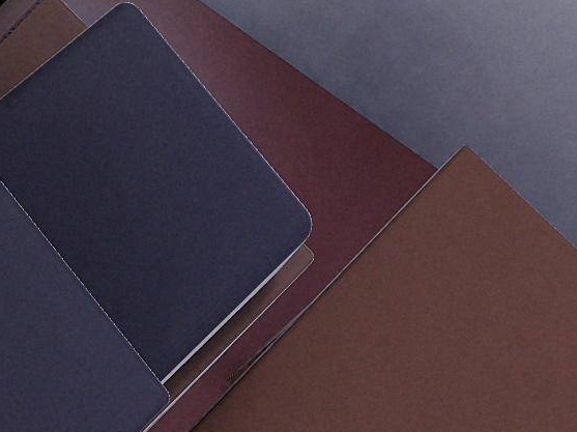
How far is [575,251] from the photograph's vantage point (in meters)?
0.688

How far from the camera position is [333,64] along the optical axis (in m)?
1.496

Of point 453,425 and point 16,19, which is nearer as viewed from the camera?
point 16,19

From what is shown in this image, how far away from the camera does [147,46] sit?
40.5 cm

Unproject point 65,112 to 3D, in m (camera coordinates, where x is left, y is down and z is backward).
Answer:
(0.103, -0.048, -0.382)

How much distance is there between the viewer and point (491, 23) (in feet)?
4.079

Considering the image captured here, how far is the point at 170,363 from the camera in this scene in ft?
1.257

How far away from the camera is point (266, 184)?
416 millimetres

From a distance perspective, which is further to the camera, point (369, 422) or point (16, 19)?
point (369, 422)

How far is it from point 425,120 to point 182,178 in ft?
3.717

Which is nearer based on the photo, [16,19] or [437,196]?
[16,19]

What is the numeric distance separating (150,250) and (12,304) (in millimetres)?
103

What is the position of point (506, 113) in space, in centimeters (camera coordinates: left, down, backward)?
(-35.3, -16.7, -137.0)

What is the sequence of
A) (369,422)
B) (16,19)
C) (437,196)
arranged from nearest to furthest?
(16,19) < (369,422) < (437,196)

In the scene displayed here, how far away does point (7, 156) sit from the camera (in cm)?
36.8

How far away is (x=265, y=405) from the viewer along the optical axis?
0.564 meters

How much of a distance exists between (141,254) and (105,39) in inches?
4.12

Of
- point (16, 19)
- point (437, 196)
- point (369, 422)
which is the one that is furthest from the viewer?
point (437, 196)

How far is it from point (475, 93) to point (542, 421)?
2.736 ft

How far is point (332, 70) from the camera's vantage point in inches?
59.46

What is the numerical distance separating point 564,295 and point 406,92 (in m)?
0.831

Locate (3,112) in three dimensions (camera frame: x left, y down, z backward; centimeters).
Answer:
(12.8, -4.6, -37.0)

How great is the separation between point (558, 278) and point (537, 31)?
64.2 cm
